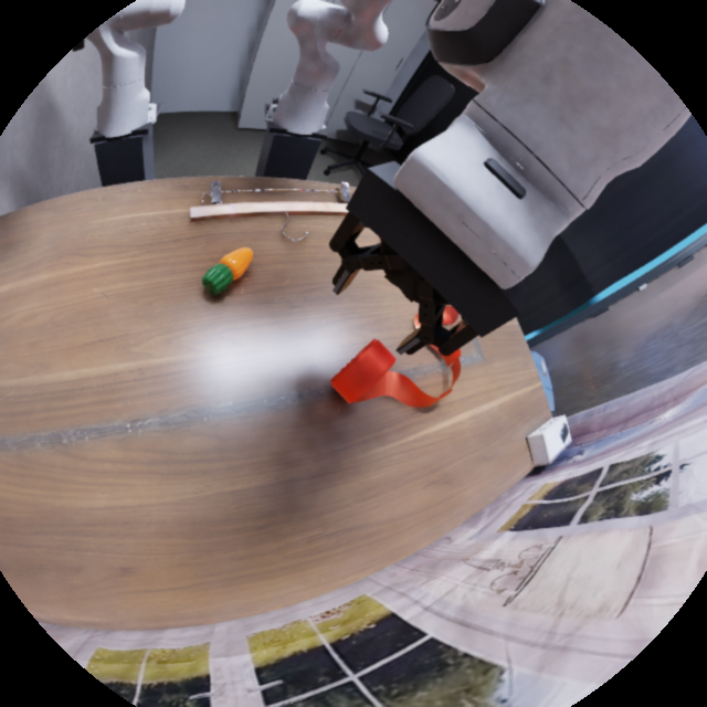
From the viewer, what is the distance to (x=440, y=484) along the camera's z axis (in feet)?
1.321

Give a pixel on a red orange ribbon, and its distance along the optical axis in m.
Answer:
(369, 372), 0.332 m

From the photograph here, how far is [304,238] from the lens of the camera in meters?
0.467

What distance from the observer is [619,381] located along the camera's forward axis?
1.149 meters

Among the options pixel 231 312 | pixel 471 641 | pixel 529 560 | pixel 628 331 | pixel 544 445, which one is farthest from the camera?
pixel 628 331

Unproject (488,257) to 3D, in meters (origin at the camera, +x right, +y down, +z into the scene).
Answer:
(0.049, -0.035, 0.092)

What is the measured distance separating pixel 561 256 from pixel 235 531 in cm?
198.4

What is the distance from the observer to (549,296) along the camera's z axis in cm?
150.2

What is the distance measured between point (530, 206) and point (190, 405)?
0.370 metres

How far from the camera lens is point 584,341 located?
4.409 feet

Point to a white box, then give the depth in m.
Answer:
(551, 431), 0.498 m

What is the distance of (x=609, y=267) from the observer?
43.56 inches

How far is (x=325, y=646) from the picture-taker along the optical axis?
16.3cm

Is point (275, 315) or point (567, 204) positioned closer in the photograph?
point (567, 204)

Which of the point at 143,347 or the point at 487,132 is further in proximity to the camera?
the point at 143,347

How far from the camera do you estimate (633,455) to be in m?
0.262

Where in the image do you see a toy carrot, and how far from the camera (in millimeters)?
[240,260], 370 millimeters

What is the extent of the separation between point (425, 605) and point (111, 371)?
0.452 m

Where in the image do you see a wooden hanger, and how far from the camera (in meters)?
[274,209], 0.462 meters

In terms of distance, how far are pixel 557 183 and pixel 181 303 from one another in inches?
16.60

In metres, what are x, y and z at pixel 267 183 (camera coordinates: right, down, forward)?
(-0.177, -0.350, 0.501)
